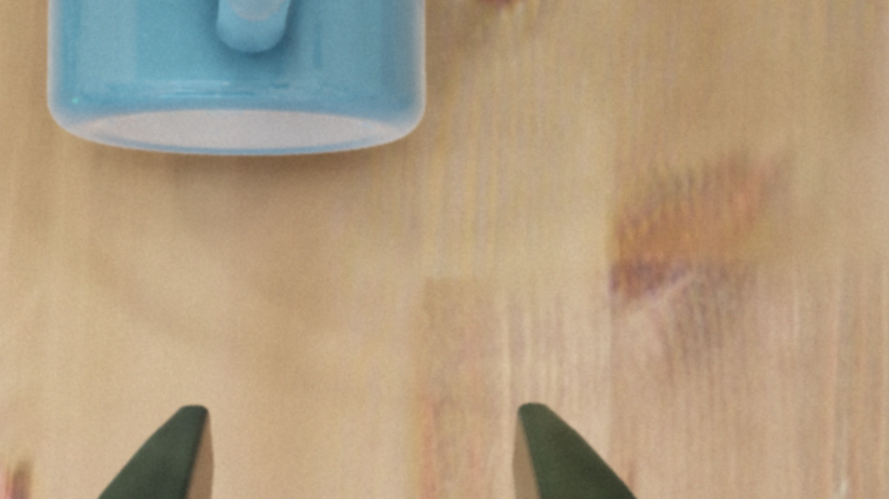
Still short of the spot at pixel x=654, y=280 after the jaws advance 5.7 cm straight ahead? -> Yes.
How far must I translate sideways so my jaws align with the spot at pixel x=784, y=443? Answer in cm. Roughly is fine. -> Right: 11 cm.
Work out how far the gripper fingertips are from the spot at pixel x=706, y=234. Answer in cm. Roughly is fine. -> 16 cm.
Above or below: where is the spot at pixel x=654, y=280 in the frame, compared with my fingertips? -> Above.
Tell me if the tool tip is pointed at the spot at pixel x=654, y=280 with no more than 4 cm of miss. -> No.
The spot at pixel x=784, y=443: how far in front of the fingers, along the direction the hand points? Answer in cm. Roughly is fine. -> 9 cm.
